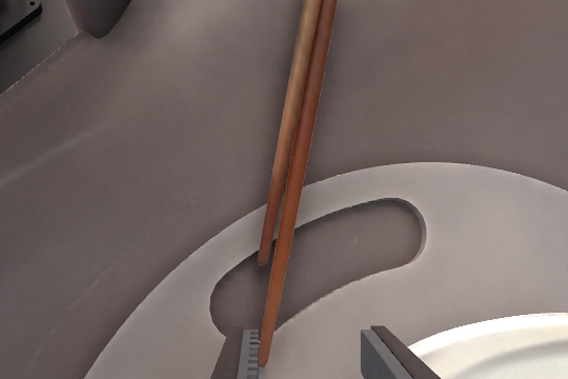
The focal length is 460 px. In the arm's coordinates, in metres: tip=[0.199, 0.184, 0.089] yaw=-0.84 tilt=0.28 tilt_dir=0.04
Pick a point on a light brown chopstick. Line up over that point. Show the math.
Light brown chopstick: at (296, 76)
Going straight down, the gripper lands at: (270, 335)
Offset right in the picture: about 0.012 m
Offset up in the picture: about 0.105 m
Picture right, in the arm's axes = (cos(yaw), sin(yaw)) = (cos(-0.84), sin(-0.84)) = (0.667, -0.745)
Picture up, in the arm's axes = (-sin(yaw), cos(yaw)) = (0.745, 0.667)
Move = offset right * picture right + offset up * picture up = 0.012 * (0.667, -0.745) + 0.105 * (0.745, 0.667) = (0.086, 0.061) m
Goal = tip + move = (0.199, 0.184) + (0.086, 0.061) = (0.285, 0.245) m
Distance to move = sqrt(0.086^2 + 0.061^2) = 0.105 m
Lined up before the move (within 0.02 m)? 0.105 >= 0.02, so no
